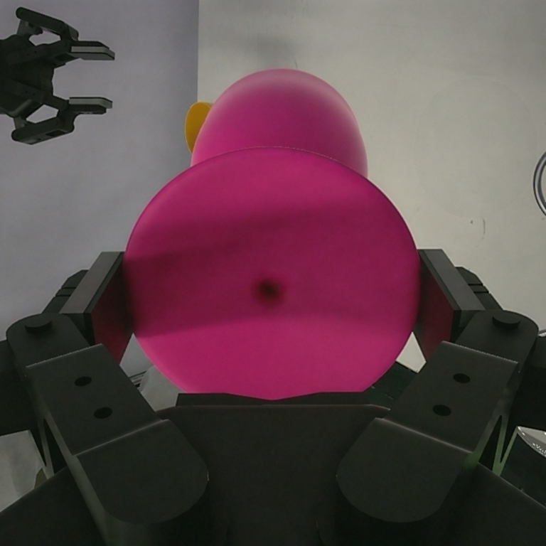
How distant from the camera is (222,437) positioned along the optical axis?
8.3cm

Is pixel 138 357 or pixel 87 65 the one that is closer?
pixel 87 65

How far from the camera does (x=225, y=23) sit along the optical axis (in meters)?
0.968

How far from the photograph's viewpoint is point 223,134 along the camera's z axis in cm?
21.8

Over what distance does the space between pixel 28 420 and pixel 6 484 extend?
727mm

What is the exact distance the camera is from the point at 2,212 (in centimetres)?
97.4

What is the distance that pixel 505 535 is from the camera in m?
0.067

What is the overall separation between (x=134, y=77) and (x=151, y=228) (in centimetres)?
99.9

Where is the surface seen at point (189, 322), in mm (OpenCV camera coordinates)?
(-22, 13, 150)

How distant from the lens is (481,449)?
7.7cm

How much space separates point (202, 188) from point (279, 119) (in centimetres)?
9.0

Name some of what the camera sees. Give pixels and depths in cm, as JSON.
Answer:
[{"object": "pink wine glass", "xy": [224, 286], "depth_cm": 14.7}]

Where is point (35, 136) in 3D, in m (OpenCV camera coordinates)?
(-0.242, -0.139, 0.581)

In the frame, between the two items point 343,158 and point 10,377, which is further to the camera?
point 343,158

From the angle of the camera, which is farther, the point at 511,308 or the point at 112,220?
the point at 112,220

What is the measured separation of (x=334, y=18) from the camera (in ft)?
2.594

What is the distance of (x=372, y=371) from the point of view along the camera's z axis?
0.499 ft

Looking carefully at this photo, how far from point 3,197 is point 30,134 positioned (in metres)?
0.440
